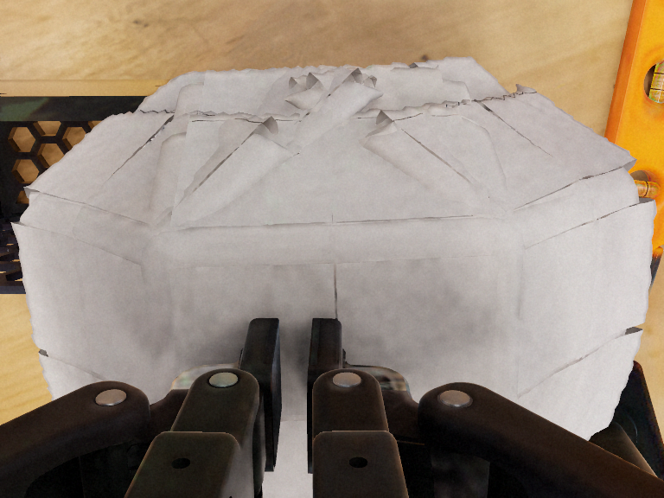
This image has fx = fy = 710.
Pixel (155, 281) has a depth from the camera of 6.0 inches.
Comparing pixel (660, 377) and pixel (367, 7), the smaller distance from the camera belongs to pixel (367, 7).
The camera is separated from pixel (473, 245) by 6.0 inches.
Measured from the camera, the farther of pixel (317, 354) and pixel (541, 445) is pixel (317, 354).
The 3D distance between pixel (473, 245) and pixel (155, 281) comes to 2.7 inches.
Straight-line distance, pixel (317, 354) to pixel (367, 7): 11.3 inches.
